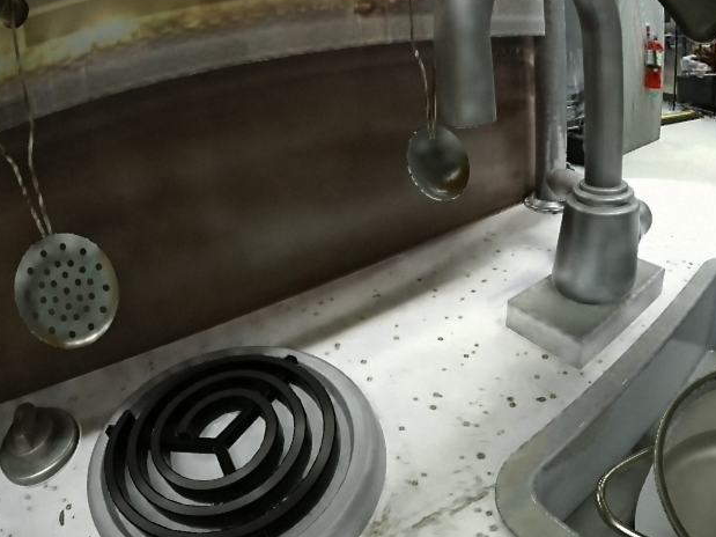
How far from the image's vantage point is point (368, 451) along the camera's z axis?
0.503ft

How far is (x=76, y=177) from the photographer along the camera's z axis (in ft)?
0.61

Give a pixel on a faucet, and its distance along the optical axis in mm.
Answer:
(462, 2), 111 mm

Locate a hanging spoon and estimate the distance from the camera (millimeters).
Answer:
(437,171), 227 millimeters

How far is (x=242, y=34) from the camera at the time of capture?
17.9cm

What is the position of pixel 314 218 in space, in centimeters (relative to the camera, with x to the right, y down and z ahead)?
(-2.7, -3.1, 26.5)

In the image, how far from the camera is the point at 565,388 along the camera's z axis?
0.17 m

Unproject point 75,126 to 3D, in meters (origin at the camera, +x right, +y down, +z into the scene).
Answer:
(-0.145, -0.065, 0.177)

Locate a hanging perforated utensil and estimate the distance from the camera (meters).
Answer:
(96, 316), 0.160 meters

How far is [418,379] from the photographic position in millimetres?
199

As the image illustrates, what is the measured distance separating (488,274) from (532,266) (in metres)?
0.03

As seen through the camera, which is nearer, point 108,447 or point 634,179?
point 108,447

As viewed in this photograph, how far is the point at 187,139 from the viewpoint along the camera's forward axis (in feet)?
0.69

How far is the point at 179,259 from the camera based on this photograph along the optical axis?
233 millimetres

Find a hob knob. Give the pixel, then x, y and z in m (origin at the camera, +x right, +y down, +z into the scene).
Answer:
[26, 438], at (-0.163, 0.087, 0.157)

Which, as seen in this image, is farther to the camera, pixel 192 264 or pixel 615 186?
pixel 192 264

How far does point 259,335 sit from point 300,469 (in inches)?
4.31

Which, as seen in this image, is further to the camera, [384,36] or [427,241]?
[427,241]

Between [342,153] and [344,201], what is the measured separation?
0.03 m

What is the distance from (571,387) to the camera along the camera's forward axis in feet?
0.57

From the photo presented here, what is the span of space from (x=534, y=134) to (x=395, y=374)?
0.821ft
